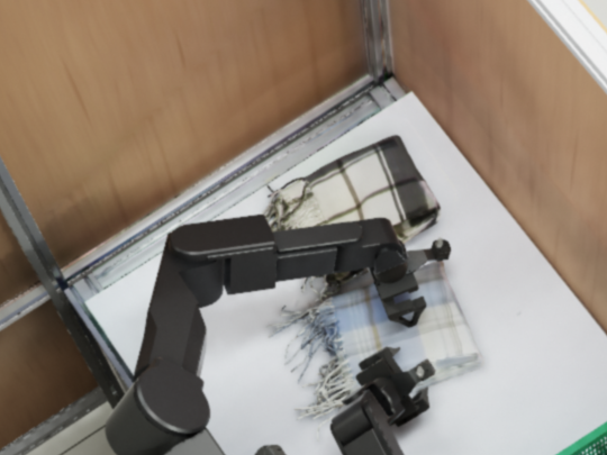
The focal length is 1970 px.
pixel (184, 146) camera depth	11.3 ft
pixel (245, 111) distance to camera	11.4 ft
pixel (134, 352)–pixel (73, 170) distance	1.1 ft
